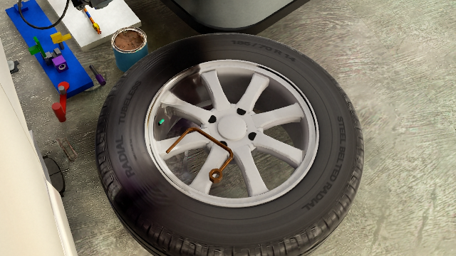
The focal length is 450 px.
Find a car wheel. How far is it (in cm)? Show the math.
Pixel: (328, 175)
Endpoints: (94, 144), (364, 144)
Size in the image = 364 - 94 = 270 px
True size ~ 59.1 cm
Depth = focal length * true size / size in the image = 450 * 59.1 / 270 = 98.5 cm
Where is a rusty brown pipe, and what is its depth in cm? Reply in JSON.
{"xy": [219, 171], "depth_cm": 93.6}
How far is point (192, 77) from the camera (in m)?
1.09
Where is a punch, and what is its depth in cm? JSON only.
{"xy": [102, 80], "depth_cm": 125.8}
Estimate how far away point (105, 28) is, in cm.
136.0
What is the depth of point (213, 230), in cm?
86.6
